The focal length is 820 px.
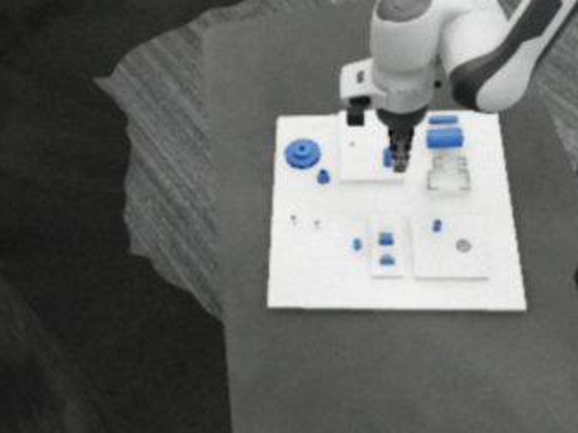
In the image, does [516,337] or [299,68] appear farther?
[299,68]

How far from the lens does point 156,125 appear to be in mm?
2508

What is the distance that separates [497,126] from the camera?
4.759 ft

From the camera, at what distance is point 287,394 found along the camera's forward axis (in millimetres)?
1230

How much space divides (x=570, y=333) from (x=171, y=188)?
1370mm

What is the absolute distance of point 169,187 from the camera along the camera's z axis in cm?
237.4

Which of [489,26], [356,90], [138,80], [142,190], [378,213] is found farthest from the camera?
[138,80]

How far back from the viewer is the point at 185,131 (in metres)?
2.48

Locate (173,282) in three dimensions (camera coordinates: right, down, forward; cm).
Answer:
(-31.2, 17.6, 220.3)

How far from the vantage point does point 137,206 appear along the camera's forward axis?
7.703 ft

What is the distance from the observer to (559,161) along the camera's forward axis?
1.41 meters

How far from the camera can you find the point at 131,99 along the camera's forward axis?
8.450ft

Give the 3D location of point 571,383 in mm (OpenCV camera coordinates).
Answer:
(391, 231, 1208)

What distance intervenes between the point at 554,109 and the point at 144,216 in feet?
3.96

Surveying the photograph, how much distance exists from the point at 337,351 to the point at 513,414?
0.26m

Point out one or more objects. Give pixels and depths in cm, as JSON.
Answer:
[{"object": "white task board", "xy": [401, 204], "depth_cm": 138.2}]

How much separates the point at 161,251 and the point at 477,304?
3.838 feet

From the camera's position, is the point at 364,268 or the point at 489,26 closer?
the point at 489,26
